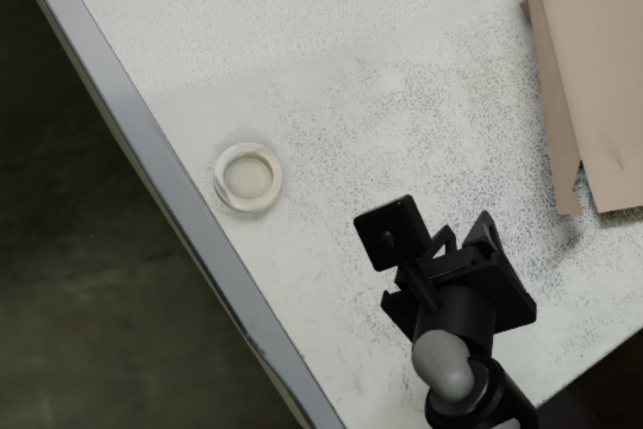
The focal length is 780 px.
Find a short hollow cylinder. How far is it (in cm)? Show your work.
Pixel: (247, 173)
Edges: (213, 178), (283, 178)
Span in pixels = 283 - 213 = 70 px
Real span ~ 6.2 cm
Distance from the camera = focal length * real span / span in pixels = 780 * 6.2 / 70 = 69.1 cm
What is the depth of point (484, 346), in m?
0.531
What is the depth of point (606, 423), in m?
1.624
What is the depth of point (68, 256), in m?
1.492
